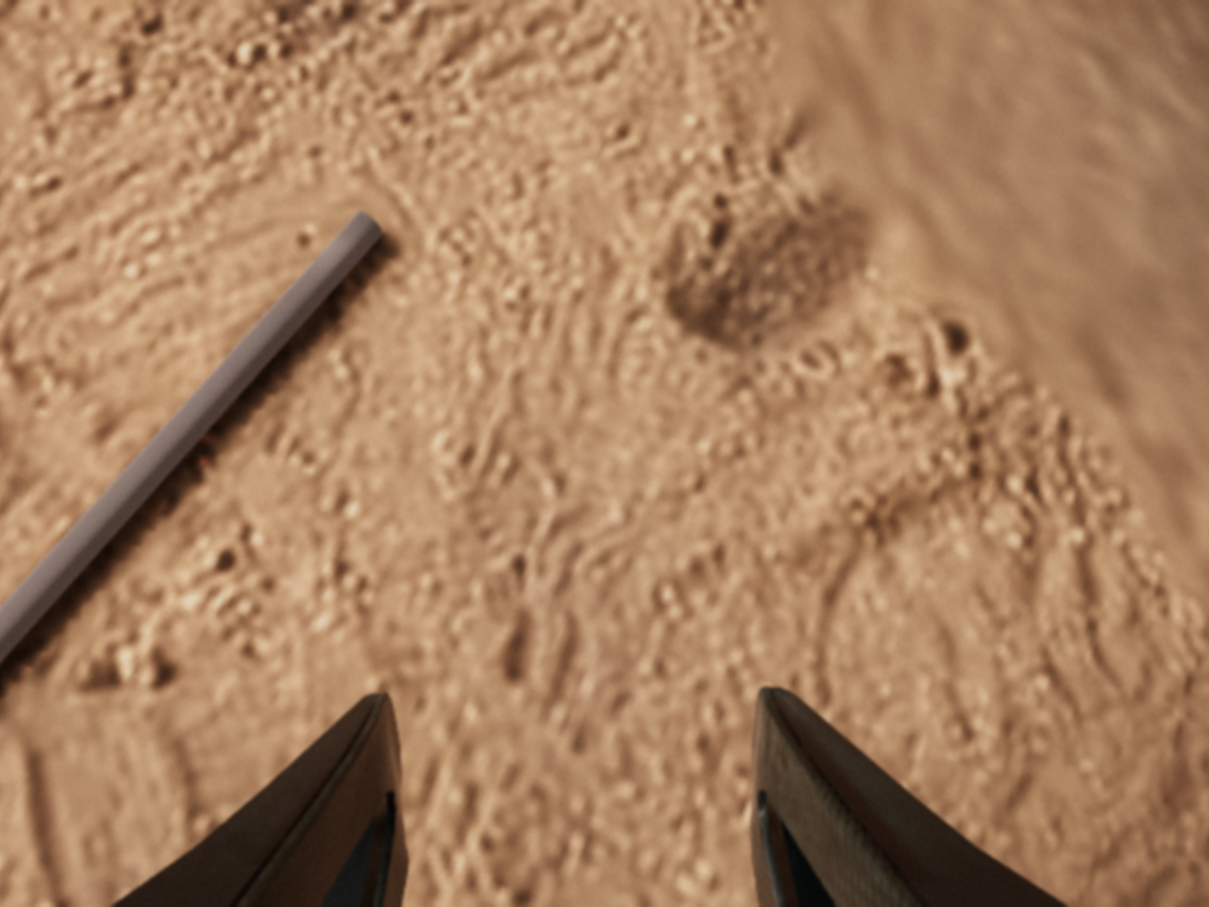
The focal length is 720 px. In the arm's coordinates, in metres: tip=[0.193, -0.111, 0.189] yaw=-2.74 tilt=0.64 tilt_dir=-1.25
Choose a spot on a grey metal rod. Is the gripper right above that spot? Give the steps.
Grey metal rod: at (356, 233)
Spot straight below the gripper: (545, 663)
Offset right in the image ≈ -0.056 m
Offset up in the image ≈ 0.131 m
Image right, in the arm's axes = (cos(yaw), sin(yaw)) = (cos(-2.74), sin(-2.74)) = (-0.920, -0.391)
Image up, in the arm's axes = (-sin(yaw), cos(yaw)) = (0.391, -0.920)
Move = offset right × image right + offset up × image up = -0.056 × (-0.920, -0.391) + 0.131 × (0.391, -0.920) = (0.103, -0.099) m
Target = tip + move = (0.193, -0.111) + (0.103, -0.099) = (0.296, -0.210) m
Distance to move = √(0.103² + (-0.099)²) = 0.143 m
Lined up (within 0.02 m)? 0.143 ≥ 0.02, so no
